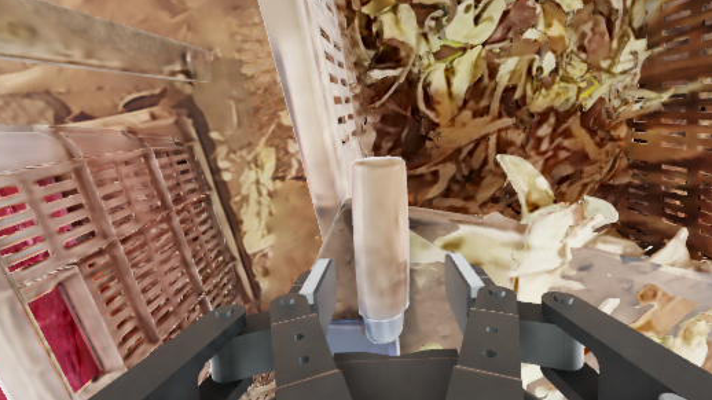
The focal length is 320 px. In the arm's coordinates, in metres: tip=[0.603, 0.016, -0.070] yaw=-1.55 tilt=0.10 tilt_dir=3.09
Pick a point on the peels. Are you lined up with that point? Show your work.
Peels: pixel (529, 253)
Where the gripper would land: (390, 274)
Gap right in the picture ≈ 0.071 m
Gap up in the picture ≈ 0.002 m
Picture right, in the arm's axes = (cos(yaw), sin(yaw)) = (cos(-1.55), sin(-1.55)) = (0.021, -1.000)
Picture up, in the arm's axes = (-sin(yaw), cos(yaw)) = (1.000, 0.021)
Move = gap right * picture right + gap up * picture up = 0.071 * (0.021, -1.000) + 0.002 * (1.000, 0.021) = (0.003, -0.071) m
New position = tip + move = (0.603, 0.016) + (0.003, -0.071) = (0.606, -0.055) m
Length of the move = sqrt(0.003^2 + (-0.071)^2) = 0.071 m
Lined up (within 0.02 m)? 0.071 >= 0.02, so no
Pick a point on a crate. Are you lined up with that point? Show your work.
Crate: pixel (136, 290)
Where the gripper would land: (390, 274)
Gap right in the picture ≈ -0.238 m
Gap up in the picture ≈ -0.080 m
Picture right, in the arm's axes = (cos(yaw), sin(yaw)) = (cos(-1.55), sin(-1.55)) = (0.021, -1.000)
Picture up, in the arm's axes = (-sin(yaw), cos(yaw)) = (1.000, 0.021)
Move = gap right * picture right + gap up * picture up = -0.238 * (0.021, -1.000) + (-0.080) * (1.000, 0.021) = (-0.085, 0.236) m
New position = tip + move = (0.603, 0.016) + (-0.085, 0.236) = (0.518, 0.252) m
Length of the move = sqrt((-0.085)^2 + 0.236^2) = 0.251 m
Lined up (within 0.02 m)? 0.251 >= 0.02, so no
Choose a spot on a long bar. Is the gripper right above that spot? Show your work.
Long bar: pixel (30, 36)
Where the gripper would land: (390, 274)
Gap right in the picture ≈ -0.225 m
Gap up in the picture ≈ 0.132 m
Picture right, in the arm's axes = (cos(yaw), sin(yaw)) = (cos(-1.55), sin(-1.55)) = (0.021, -1.000)
Picture up, in the arm's axes = (-sin(yaw), cos(yaw)) = (1.000, 0.021)
Move = gap right * picture right + gap up * picture up = -0.225 * (0.021, -1.000) + 0.132 * (1.000, 0.021) = (0.127, 0.228) m
New position = tip + move = (0.603, 0.016) + (0.127, 0.228) = (0.730, 0.244) m
Length of the move = sqrt(0.127^2 + 0.228^2) = 0.261 m
Lined up (within 0.02 m)? 0.261 >= 0.02, so no
